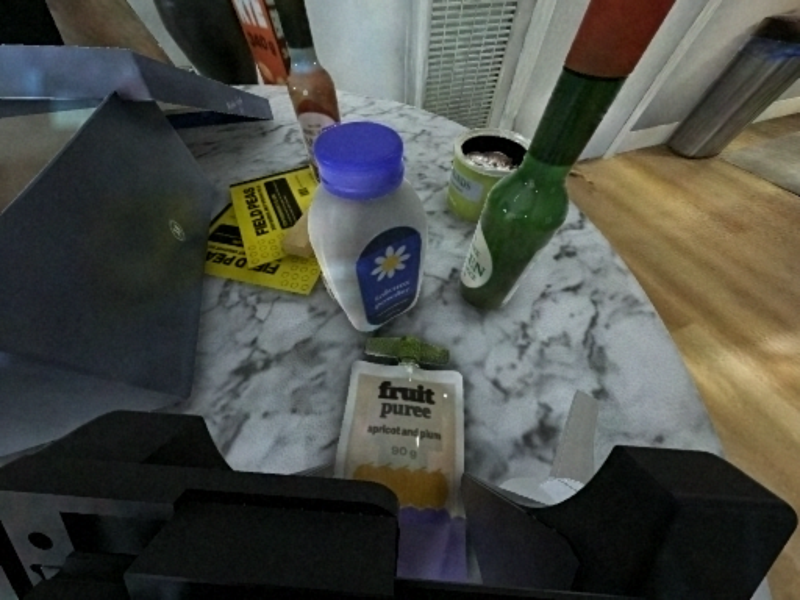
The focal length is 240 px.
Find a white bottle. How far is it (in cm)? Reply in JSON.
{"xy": [369, 233], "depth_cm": 12.0}
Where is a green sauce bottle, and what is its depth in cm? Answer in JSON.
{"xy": [502, 246], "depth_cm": 15.5}
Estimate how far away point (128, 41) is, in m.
0.54
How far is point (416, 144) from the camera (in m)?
0.38
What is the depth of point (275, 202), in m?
0.29
